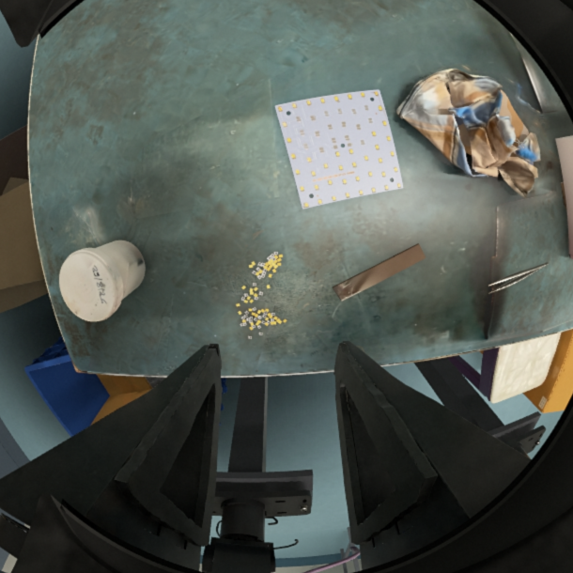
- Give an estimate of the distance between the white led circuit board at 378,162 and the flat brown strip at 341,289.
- Taking depth into account, the white led circuit board at 378,162 and the flat brown strip at 341,289 are 12.7 centimetres apart.
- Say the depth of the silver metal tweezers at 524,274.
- The silver metal tweezers at 524,274 has a depth from the camera of 28.0 centimetres.
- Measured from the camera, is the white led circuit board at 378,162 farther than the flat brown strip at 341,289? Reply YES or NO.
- NO.
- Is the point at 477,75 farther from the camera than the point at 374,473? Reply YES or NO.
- YES.
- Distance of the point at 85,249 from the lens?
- The point at 85,249 is at a depth of 19.1 centimetres.
